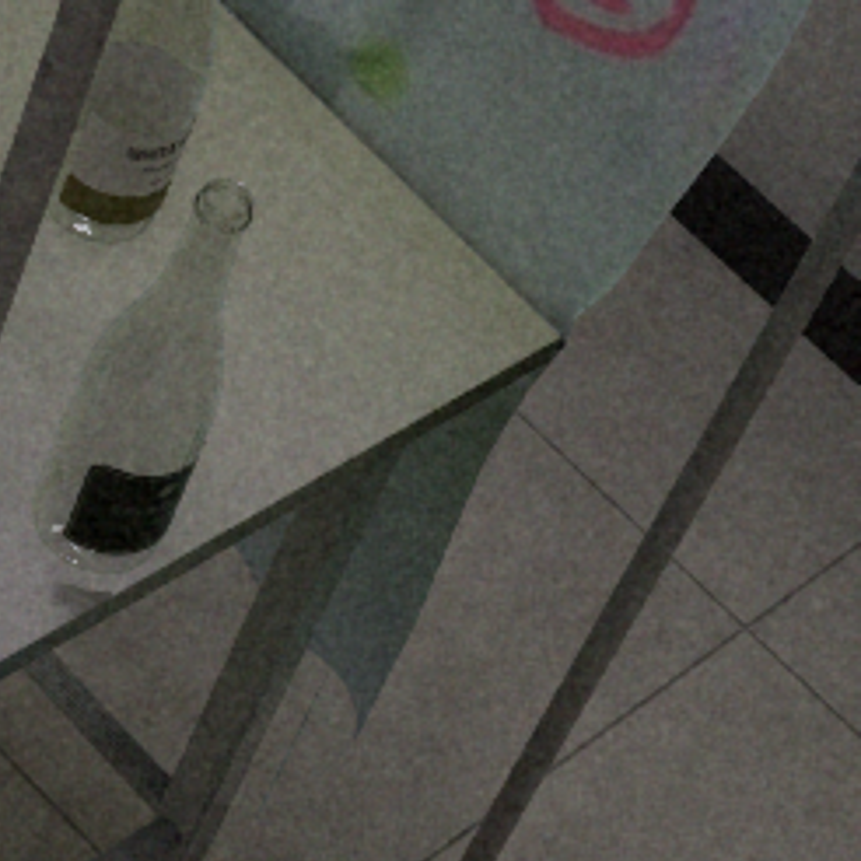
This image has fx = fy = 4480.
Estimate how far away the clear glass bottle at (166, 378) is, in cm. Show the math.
Real size: about 7.6 cm
Edges: (91, 348), (219, 400)
Apparent size = sqrt((219 - 91)^2 + (400 - 348)^2) = 138 px
Distance from the camera = focal length * real size / apparent size = 4480 * 7.6 / 138 = 246.7 cm
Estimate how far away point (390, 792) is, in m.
3.444
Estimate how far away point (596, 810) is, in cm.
347.8
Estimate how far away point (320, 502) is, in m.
2.866
